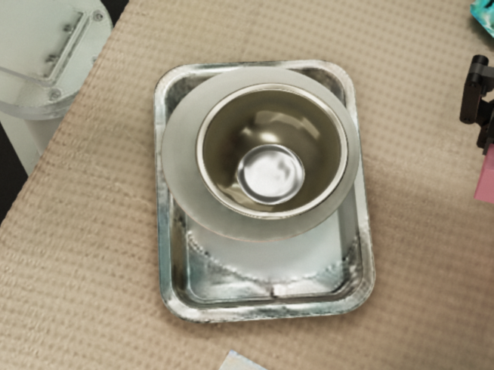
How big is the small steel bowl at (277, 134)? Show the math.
Physical span: about 13.6 cm
Opposite edges: (204, 184), (338, 117)
Span in pixels = sqrt((338 - 204)^2 + (184 - 117)^2) = 150 px
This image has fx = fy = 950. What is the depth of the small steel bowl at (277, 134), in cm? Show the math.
Depth = focal length * physical span / span in pixels = 950 * 13.6 / 150 = 86.1 cm
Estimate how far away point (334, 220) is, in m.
0.875
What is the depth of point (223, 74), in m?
0.918
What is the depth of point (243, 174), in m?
0.893
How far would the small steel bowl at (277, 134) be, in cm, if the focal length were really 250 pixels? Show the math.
Depth = focal length * physical span / span in pixels = 250 * 13.6 / 150 = 22.7 cm
